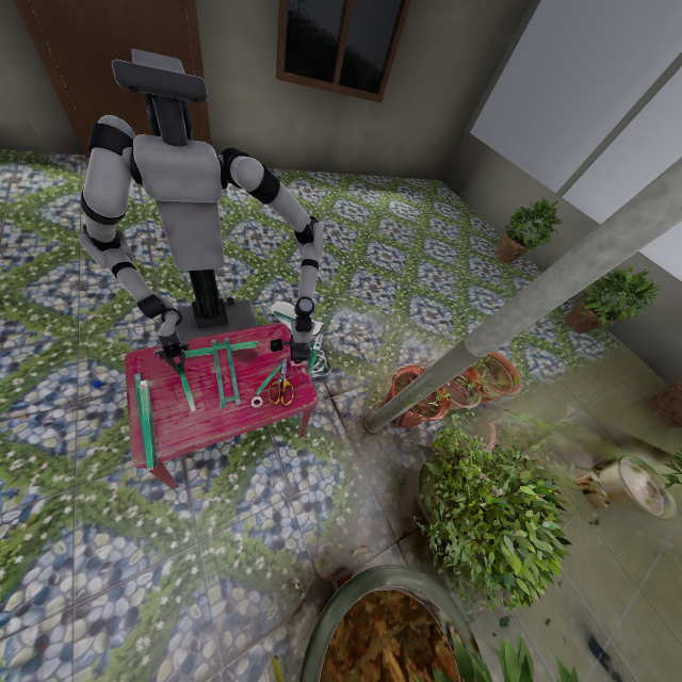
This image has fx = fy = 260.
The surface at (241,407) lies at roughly 96.1 cm from the camera.
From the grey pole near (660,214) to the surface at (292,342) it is 93.1 cm.
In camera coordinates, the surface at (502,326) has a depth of 73.6 cm.
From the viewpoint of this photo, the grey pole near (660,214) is 46.0 cm away.
